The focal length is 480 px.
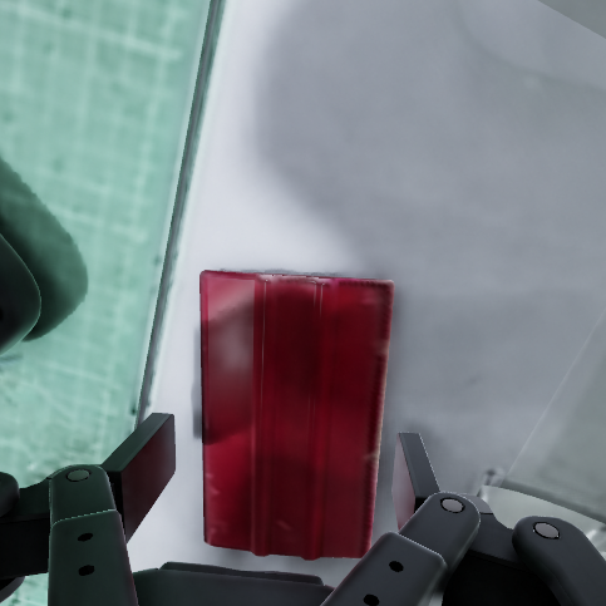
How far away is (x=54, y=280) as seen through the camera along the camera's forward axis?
0.159 m

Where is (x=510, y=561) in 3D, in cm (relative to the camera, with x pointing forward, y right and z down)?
(9.4, 4.2, 5.3)

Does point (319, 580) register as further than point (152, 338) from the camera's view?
No

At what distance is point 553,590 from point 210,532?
0.125 m

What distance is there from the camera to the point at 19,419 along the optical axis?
0.558 feet

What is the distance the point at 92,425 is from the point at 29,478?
34 mm

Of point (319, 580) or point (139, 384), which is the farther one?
point (139, 384)

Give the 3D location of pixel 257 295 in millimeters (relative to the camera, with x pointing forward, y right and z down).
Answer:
(152, -14, -2)

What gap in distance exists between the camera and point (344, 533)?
0.552 feet

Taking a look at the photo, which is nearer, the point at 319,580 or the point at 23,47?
the point at 319,580

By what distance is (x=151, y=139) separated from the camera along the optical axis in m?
0.148

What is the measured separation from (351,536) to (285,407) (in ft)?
0.183

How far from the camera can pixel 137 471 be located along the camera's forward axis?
12.6cm

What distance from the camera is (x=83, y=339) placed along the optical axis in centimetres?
16.2

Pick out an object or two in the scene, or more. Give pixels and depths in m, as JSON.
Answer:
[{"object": "red ridged rectangle", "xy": [282, 366], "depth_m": 0.157}]

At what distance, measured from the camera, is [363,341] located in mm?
154

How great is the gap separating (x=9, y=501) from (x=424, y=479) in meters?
0.095

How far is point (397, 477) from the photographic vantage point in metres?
0.141
